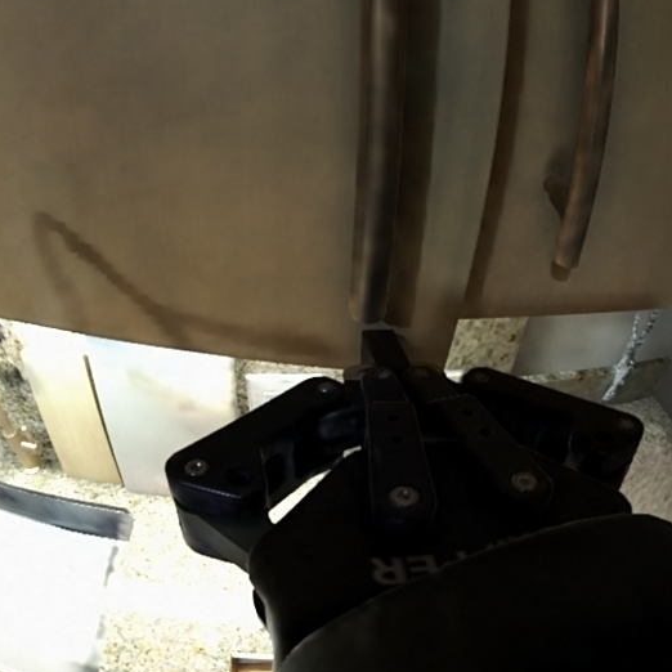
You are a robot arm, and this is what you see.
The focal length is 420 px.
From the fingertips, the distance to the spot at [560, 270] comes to 118mm.
